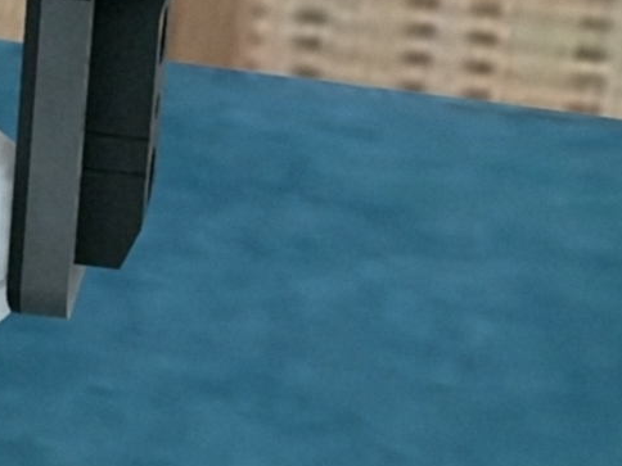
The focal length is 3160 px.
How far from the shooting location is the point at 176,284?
0.677 m

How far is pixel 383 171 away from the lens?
750 millimetres

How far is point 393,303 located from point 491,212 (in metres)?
0.062

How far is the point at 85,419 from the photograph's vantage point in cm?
61.3

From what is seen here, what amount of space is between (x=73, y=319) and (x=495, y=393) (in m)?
0.089

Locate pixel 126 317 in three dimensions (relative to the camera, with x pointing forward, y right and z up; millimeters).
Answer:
(659, -39, -18)

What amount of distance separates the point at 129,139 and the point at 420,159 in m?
0.429

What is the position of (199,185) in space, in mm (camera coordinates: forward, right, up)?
(730, -26, 11)

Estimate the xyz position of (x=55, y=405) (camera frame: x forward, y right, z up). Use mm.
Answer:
(618, -50, -34)

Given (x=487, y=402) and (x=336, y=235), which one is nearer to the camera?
(x=487, y=402)

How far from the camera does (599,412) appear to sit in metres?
0.640

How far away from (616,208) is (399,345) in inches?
4.07

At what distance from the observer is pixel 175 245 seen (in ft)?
2.283

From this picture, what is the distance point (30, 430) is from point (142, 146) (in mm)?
280

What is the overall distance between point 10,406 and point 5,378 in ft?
0.041

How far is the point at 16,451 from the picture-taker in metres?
0.598

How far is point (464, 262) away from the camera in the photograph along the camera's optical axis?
704mm

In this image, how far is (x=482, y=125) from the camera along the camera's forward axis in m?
0.785

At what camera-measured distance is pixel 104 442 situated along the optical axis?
605mm
